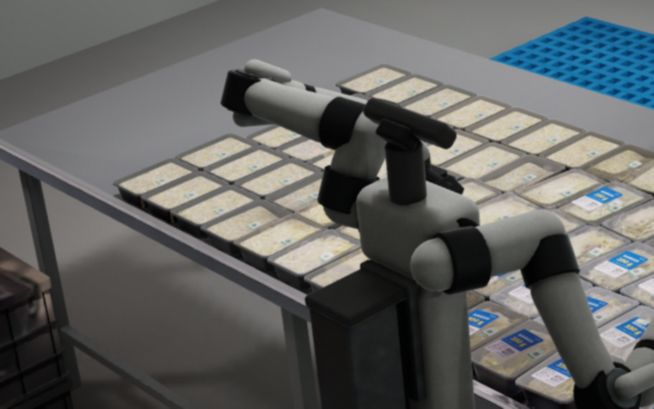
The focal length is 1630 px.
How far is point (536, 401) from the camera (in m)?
2.955
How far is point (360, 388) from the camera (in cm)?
256.5
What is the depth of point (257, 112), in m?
2.775
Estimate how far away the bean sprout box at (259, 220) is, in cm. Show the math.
True size ≈ 18.8 cm
Edges: (211, 243), (286, 209)
Size in pixels = √((286 - 211)² + (243 - 209)²) = 82 px
Depth = focal length × true size / size in pixels = 1630 × 18.8 / 82 = 373.7 cm
